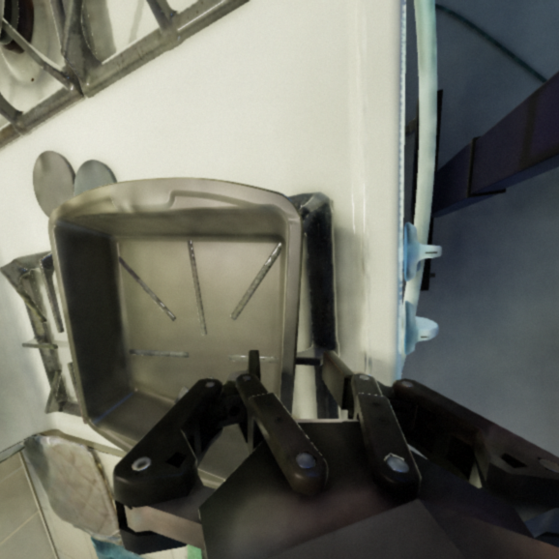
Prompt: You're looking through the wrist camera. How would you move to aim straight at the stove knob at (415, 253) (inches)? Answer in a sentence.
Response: You point straight at the stove knob at (415, 253) after moving 5 inches to the right and 3 inches up.

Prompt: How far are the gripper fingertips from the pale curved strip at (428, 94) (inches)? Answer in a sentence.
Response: From the fingertips, the distance to the pale curved strip at (428, 94) comes to 13 inches.

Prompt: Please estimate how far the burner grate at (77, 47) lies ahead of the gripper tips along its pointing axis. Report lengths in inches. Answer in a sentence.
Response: To be level with the burner grate at (77, 47), the gripper must still advance 4 inches.

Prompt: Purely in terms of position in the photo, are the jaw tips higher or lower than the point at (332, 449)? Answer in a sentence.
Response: The jaw tips are higher in the photo.

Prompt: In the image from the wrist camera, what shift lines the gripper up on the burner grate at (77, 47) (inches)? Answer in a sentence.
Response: For the TCP to aim directly at the burner grate at (77, 47), the required in-plane correction is 7 inches to the left and 10 inches up.

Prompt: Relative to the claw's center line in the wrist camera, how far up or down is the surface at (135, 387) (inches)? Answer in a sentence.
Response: The vertical component of the surface at (135, 387)'s offset from the gripper axis, in the wrist image, is 3 inches down.

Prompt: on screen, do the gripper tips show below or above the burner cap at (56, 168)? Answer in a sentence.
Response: In the photo, the gripper tips are below the burner cap at (56, 168).

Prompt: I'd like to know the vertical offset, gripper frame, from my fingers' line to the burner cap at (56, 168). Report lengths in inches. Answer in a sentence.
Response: In the wrist view, the vertical jog that puts the tool tip in line with the burner cap at (56, 168) is 7 inches up.

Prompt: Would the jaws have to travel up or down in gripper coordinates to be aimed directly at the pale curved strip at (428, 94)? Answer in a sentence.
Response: For pointing at the pale curved strip at (428, 94), the required vertical shift in the gripper's own frame is up.

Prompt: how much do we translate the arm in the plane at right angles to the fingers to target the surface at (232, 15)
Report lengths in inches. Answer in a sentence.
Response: The sideways and vertical offset from the gripper's axis to the surface at (232, 15) is 2 inches to the left and 10 inches up.

